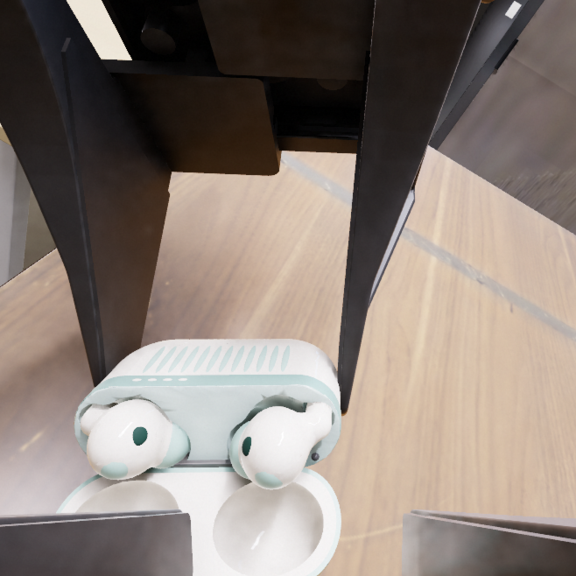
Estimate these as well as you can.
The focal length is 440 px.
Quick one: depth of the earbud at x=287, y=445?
about 9.8 centimeters
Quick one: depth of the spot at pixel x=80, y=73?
about 10.2 centimeters
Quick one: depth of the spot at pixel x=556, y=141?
about 149.8 centimeters
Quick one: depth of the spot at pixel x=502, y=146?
about 158.5 centimeters
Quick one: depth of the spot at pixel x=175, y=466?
about 11.6 centimeters
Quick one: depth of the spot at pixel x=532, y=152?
about 155.8 centimeters
